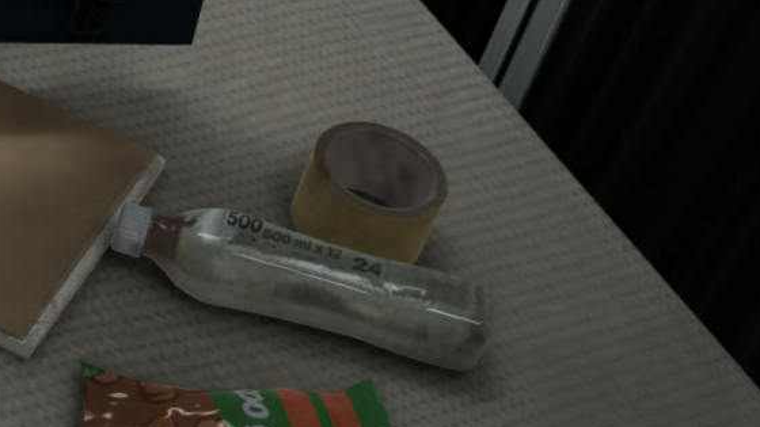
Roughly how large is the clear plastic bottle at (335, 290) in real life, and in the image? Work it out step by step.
Physical span ≈ 21.7 cm
Endpoints: (146, 235), (489, 336)
Span in the image = √((489 − 146)² + (336 − 235)²) = 358 px
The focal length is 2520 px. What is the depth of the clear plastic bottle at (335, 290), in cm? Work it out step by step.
Distance from the camera = focal length × physical span / span in the image = 2520 × 21.7 / 358 = 152.7 cm
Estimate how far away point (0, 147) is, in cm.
157.0
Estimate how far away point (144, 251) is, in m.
1.526
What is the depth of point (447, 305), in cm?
153.1
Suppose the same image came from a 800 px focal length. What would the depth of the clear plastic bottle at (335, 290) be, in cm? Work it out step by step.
Distance from the camera = focal length × physical span / span in the image = 800 × 21.7 / 358 = 48.5 cm
